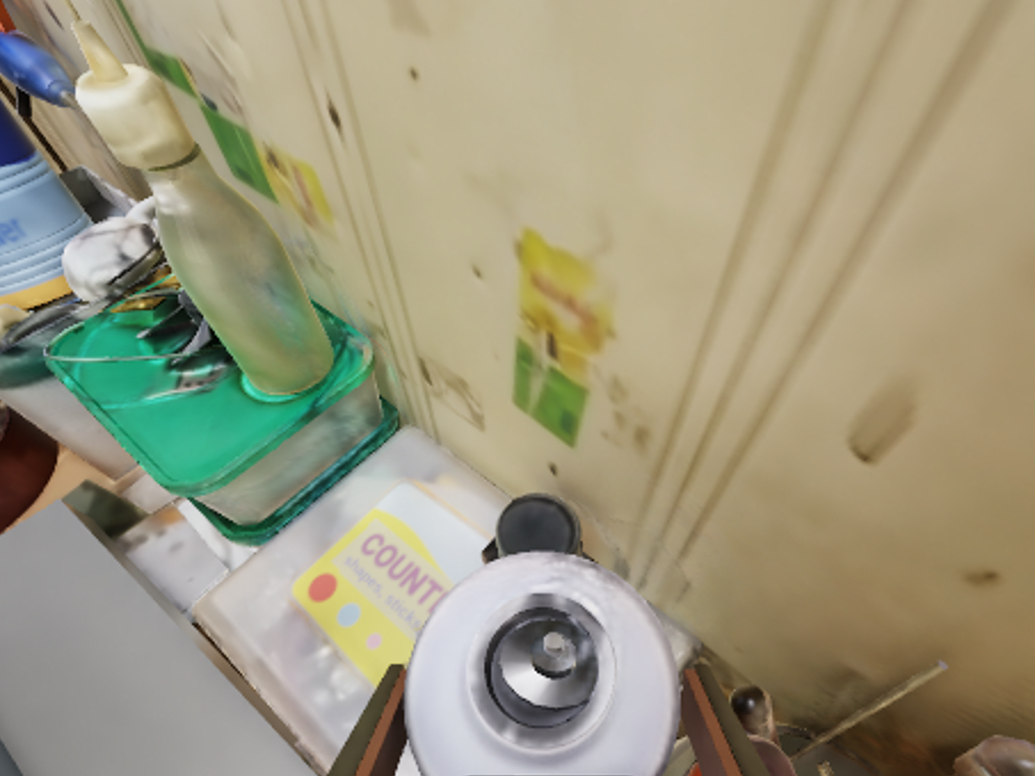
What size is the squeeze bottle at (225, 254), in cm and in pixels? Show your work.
Physical size ≈ 12.9 cm
Edge pixels: (166, 166), (313, 385)
Size in the image = √((313 − 166)² + (385 − 166)²) = 264 px
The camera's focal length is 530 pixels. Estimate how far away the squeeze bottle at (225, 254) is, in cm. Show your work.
Depth = focal length × physical size ÷ size in the image = 530 × 12.9 ÷ 264 = 25.9 cm
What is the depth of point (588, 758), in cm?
11.6
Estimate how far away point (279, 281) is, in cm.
27.3
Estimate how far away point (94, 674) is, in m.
0.323
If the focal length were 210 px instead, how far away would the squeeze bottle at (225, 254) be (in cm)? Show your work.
Depth = focal length × physical size ÷ size in the image = 210 × 12.9 ÷ 264 = 10.3 cm
